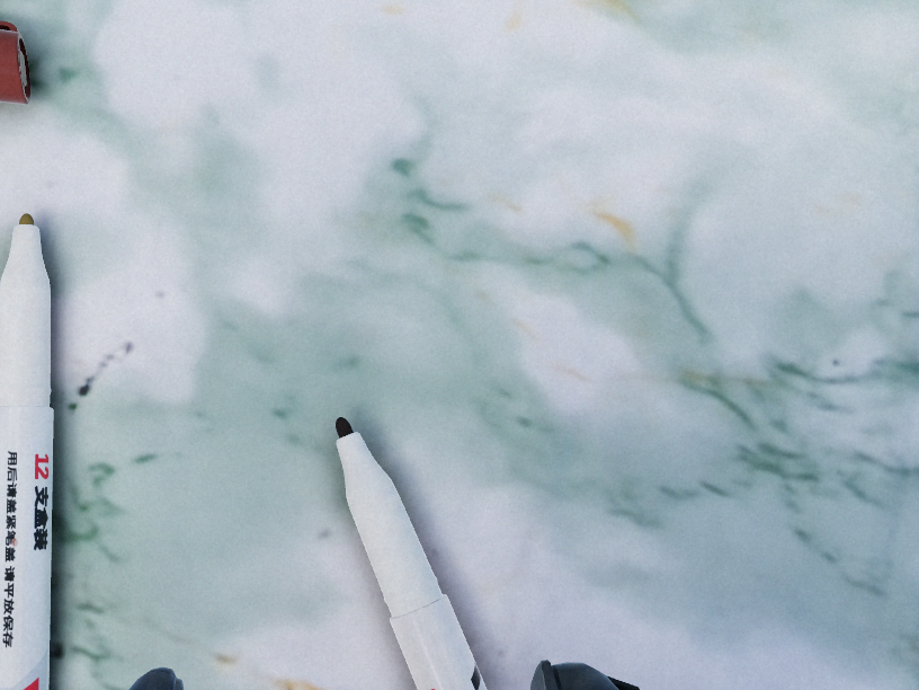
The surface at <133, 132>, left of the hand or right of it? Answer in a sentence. To center on the surface at <133, 132>, the arm must translate left.
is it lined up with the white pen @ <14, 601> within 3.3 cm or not no
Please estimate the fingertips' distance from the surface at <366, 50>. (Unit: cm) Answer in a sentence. From the end effector fingertips to the surface at <366, 50> it is 13.9 cm.
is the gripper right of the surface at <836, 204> no
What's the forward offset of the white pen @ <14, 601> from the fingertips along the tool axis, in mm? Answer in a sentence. For the fingertips to be even with the white pen @ <14, 601>, the arm must advance 67 mm.
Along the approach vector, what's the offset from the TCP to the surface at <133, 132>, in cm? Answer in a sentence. In the gripper's forward direction, the gap from the tips to the surface at <133, 132> measures 12.9 cm.
